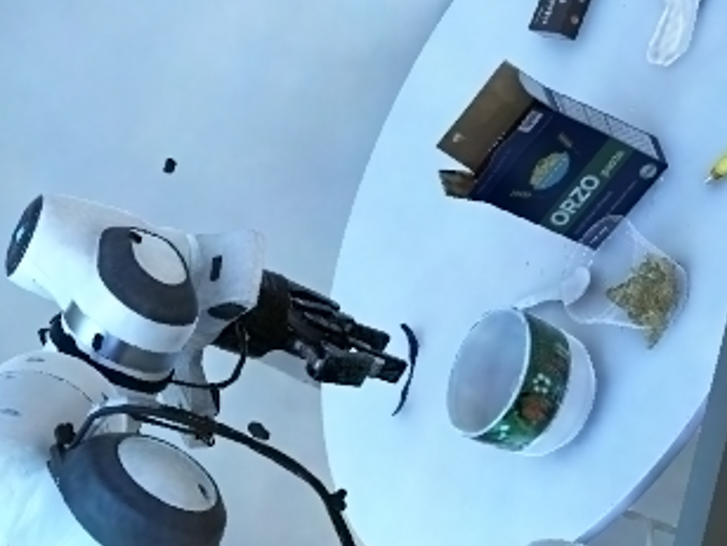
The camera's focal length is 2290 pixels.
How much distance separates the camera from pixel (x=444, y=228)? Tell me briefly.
Pixel (x=444, y=228) has a depth from the camera of 2.32 m.
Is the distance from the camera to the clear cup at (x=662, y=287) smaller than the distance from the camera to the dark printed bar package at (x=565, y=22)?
Yes.
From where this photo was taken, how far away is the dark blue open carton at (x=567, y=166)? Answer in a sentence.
The camera's distance to the dark blue open carton at (x=567, y=166) comes out to 2.00 m.
